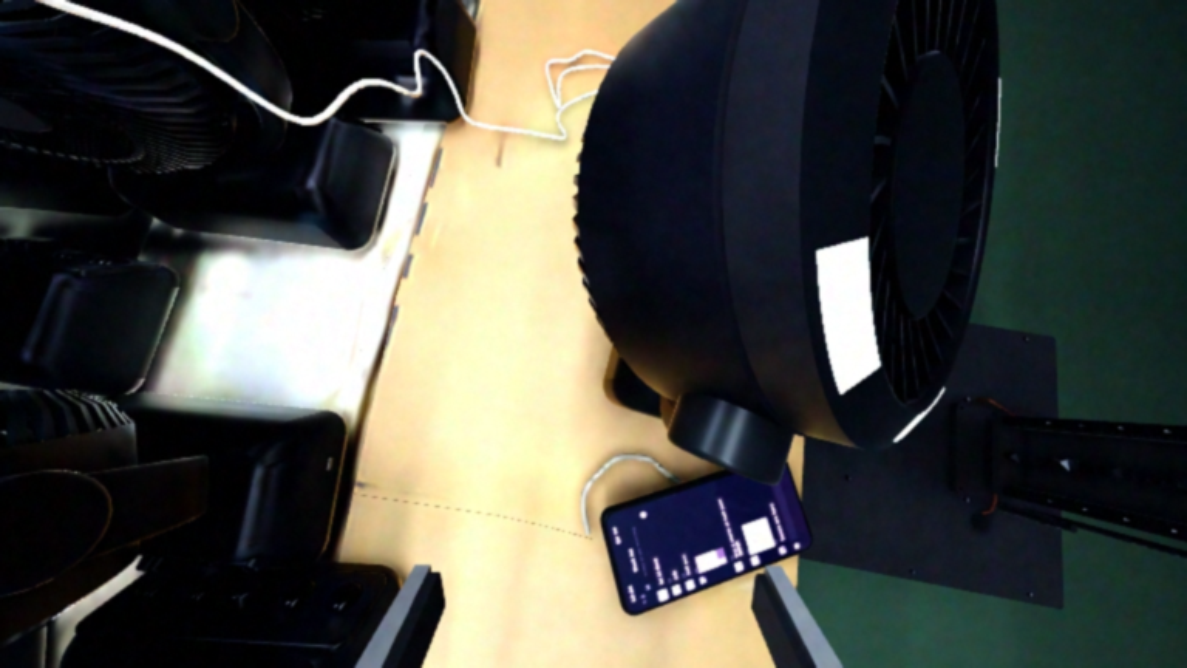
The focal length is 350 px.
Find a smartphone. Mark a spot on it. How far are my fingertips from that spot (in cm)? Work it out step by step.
Where the fingertips would meet: pixel (597, 587), depth ≈ 9.3 cm
Smartphone: pixel (654, 532), depth ≈ 27.1 cm
Forward = object depth - fingertip depth = 27.1 - 9.3 = 17.8 cm
Right of the fingertips ≈ 4.6 cm
Down from the fingertips ≈ 8.6 cm
Distance = sqrt(forward^2 + right^2 + down^2) = sqrt(17.8^2 + 4.6^2 + 8.6^2) = 20.3 cm
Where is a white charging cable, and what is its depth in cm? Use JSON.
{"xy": [101, 19], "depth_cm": 13.4}
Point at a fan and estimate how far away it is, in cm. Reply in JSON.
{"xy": [54, 520], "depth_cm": 13.8}
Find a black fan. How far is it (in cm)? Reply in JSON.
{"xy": [807, 169], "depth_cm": 6.9}
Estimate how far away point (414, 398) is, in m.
0.316
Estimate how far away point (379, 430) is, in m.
0.312
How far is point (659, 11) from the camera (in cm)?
37.9
